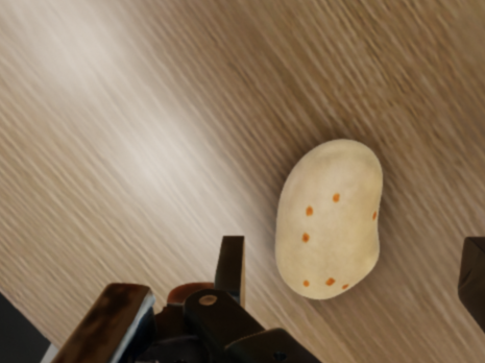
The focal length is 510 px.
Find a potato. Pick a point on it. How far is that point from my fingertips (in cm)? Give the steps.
Where the fingertips would meet: at (348, 250), depth ≈ 16.7 cm
Potato: at (333, 240), depth ≈ 17.9 cm
Forward = object depth - fingertip depth = 17.9 - 16.7 = 1.2 cm
Right of the fingertips ≈ -0.2 cm
Down from the fingertips ≈ -0.2 cm
Distance = sqrt(forward^2 + right^2 + down^2) = sqrt(1.2^2 + (-0.2)^2 + (-0.2)^2) = 1.2 cm
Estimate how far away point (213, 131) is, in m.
0.199
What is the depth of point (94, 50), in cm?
19.2
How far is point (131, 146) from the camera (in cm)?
20.3
